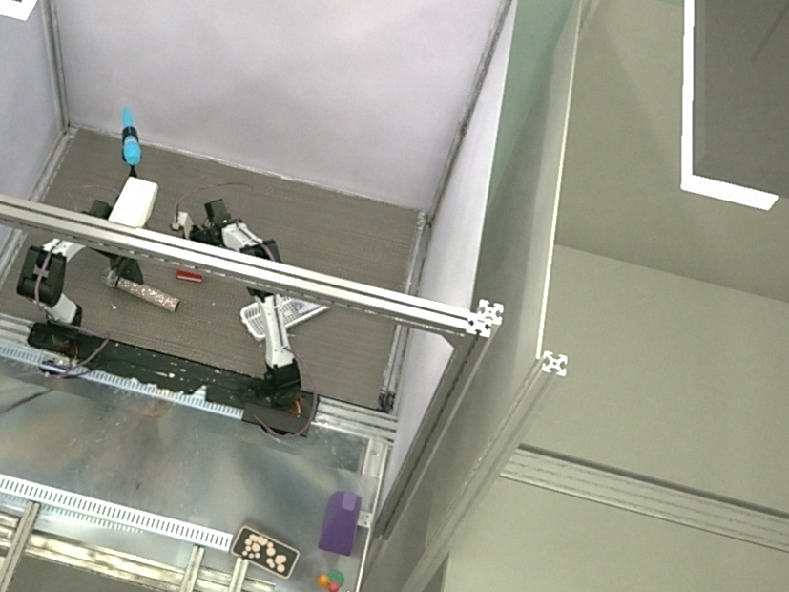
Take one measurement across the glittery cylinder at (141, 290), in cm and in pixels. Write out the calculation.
True span ≈ 23.5 cm
Opposite edges: (102, 273), (177, 307)
Apparent span = √((177 − 102)² + (307 − 273)²) = 82 px
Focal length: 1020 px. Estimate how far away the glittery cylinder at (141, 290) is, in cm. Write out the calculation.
Depth = focal length × true span / apparent span = 1020 × 23.5 / 82 = 292.3 cm
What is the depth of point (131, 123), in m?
2.894
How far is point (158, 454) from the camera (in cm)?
262.6
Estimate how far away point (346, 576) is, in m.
2.499
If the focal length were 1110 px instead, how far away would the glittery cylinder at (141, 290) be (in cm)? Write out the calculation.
Depth = focal length × true span / apparent span = 1110 × 23.5 / 82 = 318.1 cm
